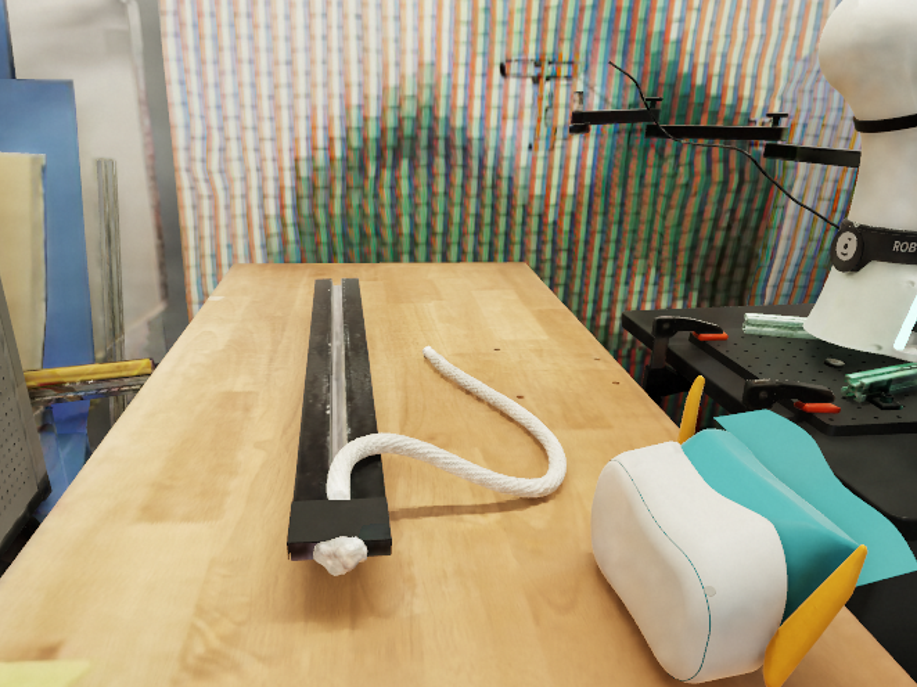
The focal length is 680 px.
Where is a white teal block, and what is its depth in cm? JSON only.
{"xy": [669, 533], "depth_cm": 39.3}
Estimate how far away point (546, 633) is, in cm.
44.9
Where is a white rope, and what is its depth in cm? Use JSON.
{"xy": [401, 446], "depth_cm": 55.1}
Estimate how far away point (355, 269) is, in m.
1.36
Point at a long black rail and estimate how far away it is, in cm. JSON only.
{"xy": [333, 543], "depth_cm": 44.2}
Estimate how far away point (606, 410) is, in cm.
76.4
